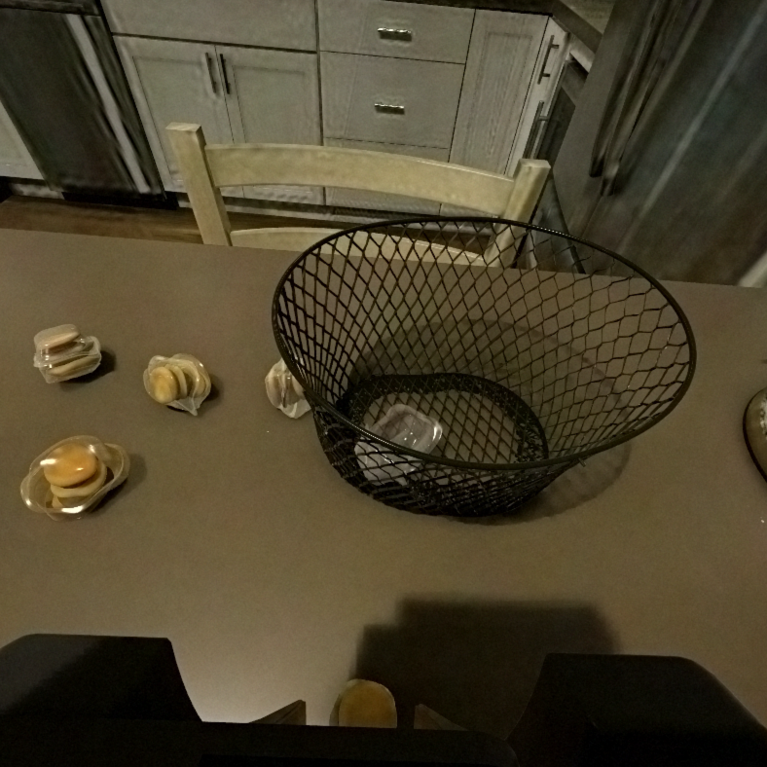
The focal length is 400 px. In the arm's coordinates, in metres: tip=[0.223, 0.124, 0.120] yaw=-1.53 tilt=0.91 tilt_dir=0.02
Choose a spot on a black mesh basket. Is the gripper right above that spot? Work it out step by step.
Black mesh basket: at (377, 383)
Going straight down, the gripper lands at: (359, 714)
Error right in the image ≈ 0.003 m
Error up in the image ≈ 0.204 m
Image right, in the arm's axes = (cos(yaw), sin(yaw)) = (cos(-1.53), sin(-1.53)) = (0.041, -0.999)
Image up, in the arm's axes = (-sin(yaw), cos(yaw)) = (0.999, 0.041)
Move = error right * image right + error up * image up = 0.003 * (0.041, -0.999) + 0.204 * (0.999, 0.041) = (0.204, 0.005) m
New position = tip + move = (0.223, 0.124) + (0.204, 0.005) = (0.427, 0.129) m
Distance to move = sqrt(0.204^2 + 0.005^2) = 0.204 m
Lined up (within 0.02 m)? 0.204 >= 0.02, so no
